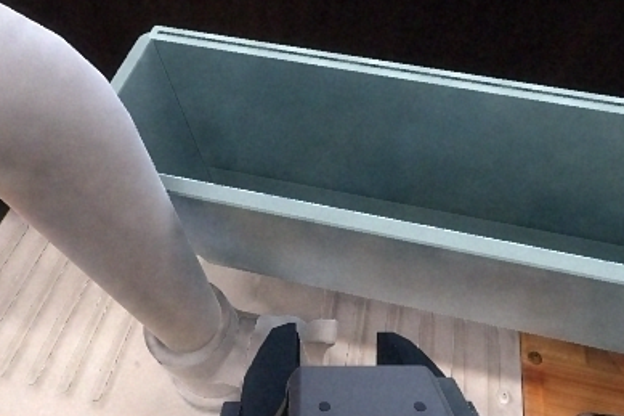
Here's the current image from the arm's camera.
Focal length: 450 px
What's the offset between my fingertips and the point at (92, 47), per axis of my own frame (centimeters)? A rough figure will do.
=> Left: 19 centimetres, up: 13 centimetres, forward: 24 centimetres.
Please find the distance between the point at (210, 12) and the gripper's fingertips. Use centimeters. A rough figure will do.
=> Approx. 25 centimetres.
